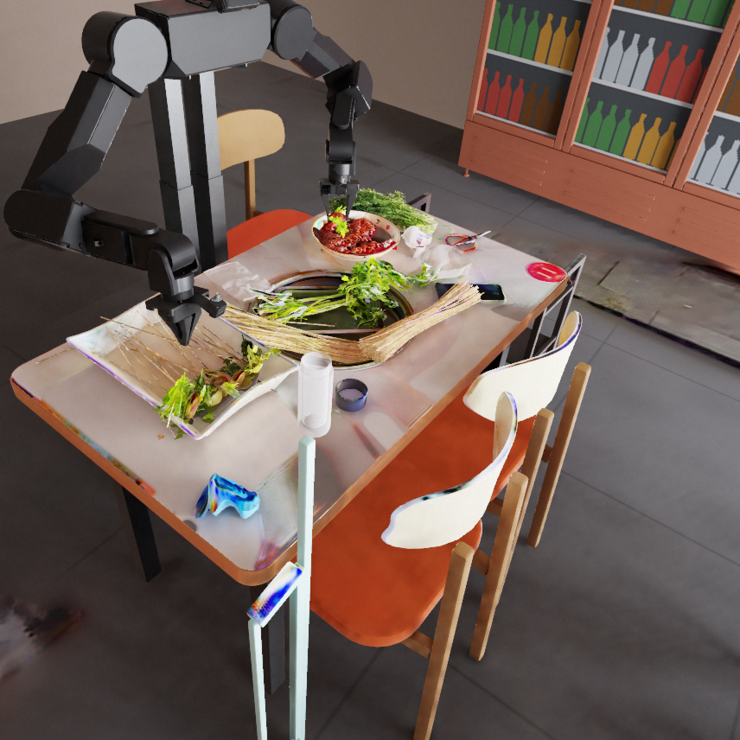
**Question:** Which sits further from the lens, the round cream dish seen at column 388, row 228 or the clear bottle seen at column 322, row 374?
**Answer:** The round cream dish.

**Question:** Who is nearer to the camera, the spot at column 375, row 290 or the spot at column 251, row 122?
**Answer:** The spot at column 375, row 290.

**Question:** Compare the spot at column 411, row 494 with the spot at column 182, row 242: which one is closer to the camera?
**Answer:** The spot at column 182, row 242.

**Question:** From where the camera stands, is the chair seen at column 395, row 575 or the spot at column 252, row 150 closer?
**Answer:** The chair seen at column 395, row 575.

